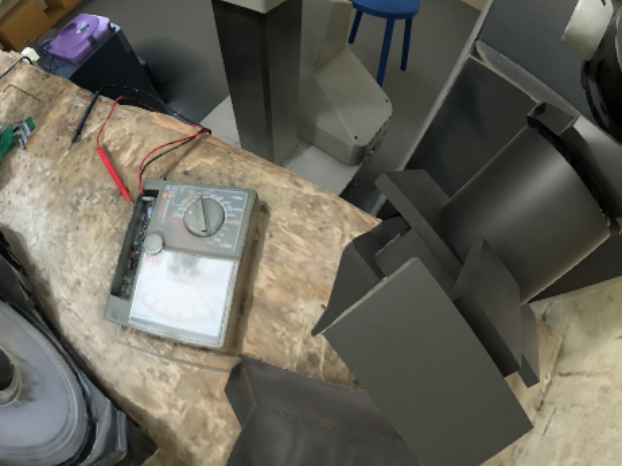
Between the purple appliance at pixel column 86, row 28 and the grey analog multimeter at pixel column 171, row 280, the greater distance from the camera belongs to the purple appliance.
The spot at column 327, row 437 appears at a camera distance of 0.259 meters.
As far as I can tell, the spot at column 372, row 169 is 1.256 meters from the camera.
